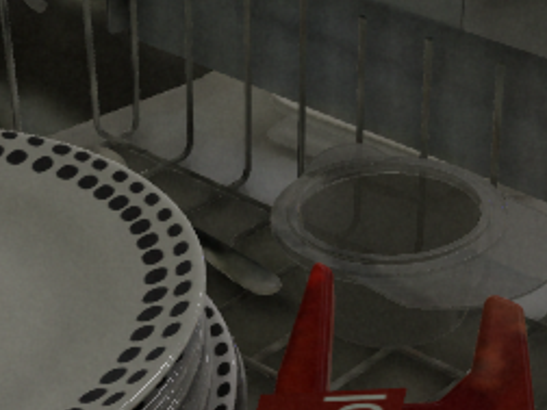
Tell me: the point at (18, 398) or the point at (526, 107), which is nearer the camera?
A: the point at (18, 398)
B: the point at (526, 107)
A
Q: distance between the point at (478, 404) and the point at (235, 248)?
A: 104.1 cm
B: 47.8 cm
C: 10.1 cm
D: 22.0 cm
D
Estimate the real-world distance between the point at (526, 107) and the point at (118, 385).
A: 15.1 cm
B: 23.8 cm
B
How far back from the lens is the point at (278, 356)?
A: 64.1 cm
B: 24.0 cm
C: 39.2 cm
A
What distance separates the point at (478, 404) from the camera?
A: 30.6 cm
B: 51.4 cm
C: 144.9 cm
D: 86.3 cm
B
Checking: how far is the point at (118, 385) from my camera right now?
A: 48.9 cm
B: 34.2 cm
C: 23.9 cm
A
